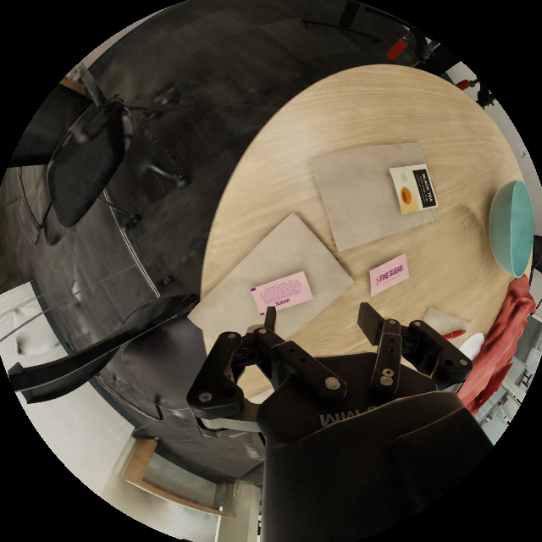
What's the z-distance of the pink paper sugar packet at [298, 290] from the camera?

About 20.8 cm

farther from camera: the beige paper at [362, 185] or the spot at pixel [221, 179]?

The spot at pixel [221, 179]

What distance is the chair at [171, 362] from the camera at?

About 53.9 cm

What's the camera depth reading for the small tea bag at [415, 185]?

About 17.4 cm

